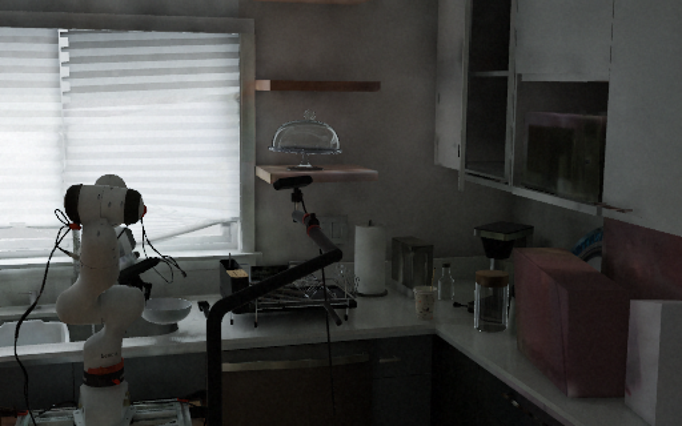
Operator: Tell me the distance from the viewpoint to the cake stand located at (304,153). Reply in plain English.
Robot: Close to 3.28m.
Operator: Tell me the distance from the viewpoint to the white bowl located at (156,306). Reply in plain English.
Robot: Close to 2.98m.
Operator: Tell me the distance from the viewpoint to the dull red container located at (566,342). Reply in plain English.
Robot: Close to 2.33m.
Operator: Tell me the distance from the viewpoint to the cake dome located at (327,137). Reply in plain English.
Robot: Close to 3.19m.
